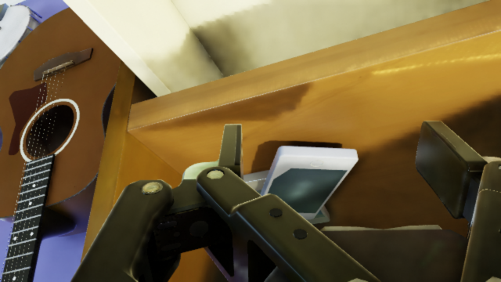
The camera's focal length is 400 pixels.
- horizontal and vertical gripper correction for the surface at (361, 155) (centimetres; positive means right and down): (+4.6, +5.9)
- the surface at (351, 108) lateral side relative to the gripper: right
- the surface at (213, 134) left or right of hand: left
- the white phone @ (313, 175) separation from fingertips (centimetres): 10.4
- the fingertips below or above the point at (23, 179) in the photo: above
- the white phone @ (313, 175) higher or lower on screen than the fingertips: lower
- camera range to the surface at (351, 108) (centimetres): 23.4
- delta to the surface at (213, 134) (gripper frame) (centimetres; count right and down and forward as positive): (-5.6, +3.3, +7.7)
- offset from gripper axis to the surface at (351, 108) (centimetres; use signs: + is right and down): (+2.7, +1.1)
